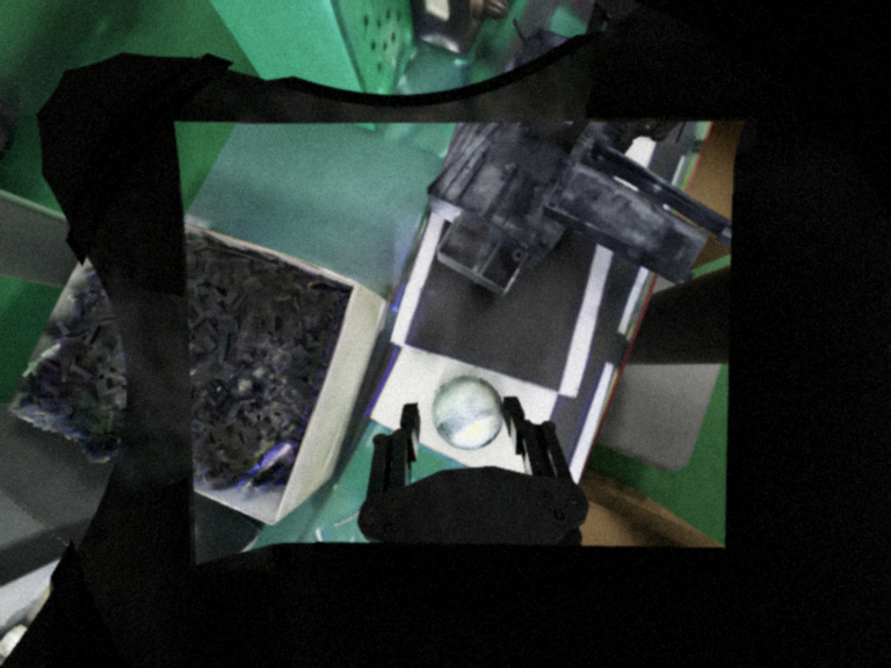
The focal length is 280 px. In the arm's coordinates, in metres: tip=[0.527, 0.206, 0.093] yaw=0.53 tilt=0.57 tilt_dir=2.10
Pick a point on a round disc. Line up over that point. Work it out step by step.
Round disc: pixel (477, 425)
Where the gripper would land: (460, 403)
Offset right in the image ≈ 0.011 m
Offset up in the image ≈ -0.015 m
Image right, in the arm's axes = (cos(yaw), sin(yaw)) = (cos(0.53), sin(0.53)) = (0.863, 0.506)
Image up, in the arm's axes = (-sin(yaw), cos(yaw)) = (-0.506, 0.863)
Move = offset right × image right + offset up × image up = 0.011 × (0.863, 0.506) + (-0.015) × (-0.506, 0.863) = (0.017, -0.007) m
Goal = tip + move = (0.527, 0.206) + (0.017, -0.007) = (0.544, 0.199) m
Length of the move = √(0.017² + (-0.007)²) = 0.018 m
Lined up before the move (within 0.02 m)? 0.018 < 0.02, so yes
